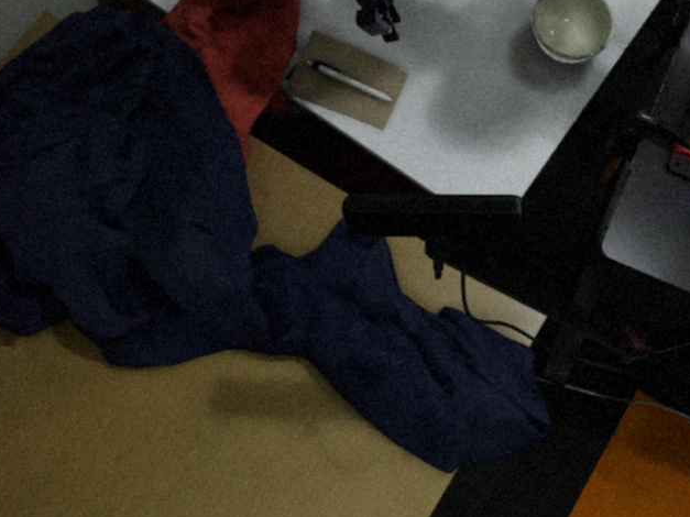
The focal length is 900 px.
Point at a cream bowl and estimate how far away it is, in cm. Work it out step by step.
Location: (583, 21)
Opposite edges: (534, 35), (610, 9)
Size in pixels = √((610 - 534)² + (35 - 9)²) = 80 px
True size ≈ 13.2 cm
Depth = focal length · true size / size in pixels = 900 · 13.2 / 80 = 148.5 cm
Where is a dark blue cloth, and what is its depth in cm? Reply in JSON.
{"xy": [123, 151], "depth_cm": 131.9}
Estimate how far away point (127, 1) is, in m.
1.60
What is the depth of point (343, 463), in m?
1.26
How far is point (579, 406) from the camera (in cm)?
203.6
